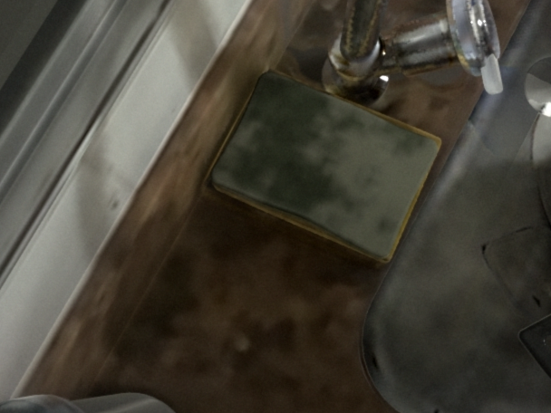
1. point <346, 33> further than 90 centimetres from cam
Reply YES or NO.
NO
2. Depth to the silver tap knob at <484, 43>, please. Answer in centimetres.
44.4 centimetres
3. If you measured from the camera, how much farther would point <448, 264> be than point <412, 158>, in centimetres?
16.4 centimetres
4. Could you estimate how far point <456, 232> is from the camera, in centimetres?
63.0 centimetres
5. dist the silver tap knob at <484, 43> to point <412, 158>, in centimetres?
7.1 centimetres
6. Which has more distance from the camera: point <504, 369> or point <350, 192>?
point <504, 369>
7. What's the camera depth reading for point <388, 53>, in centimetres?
47.0 centimetres
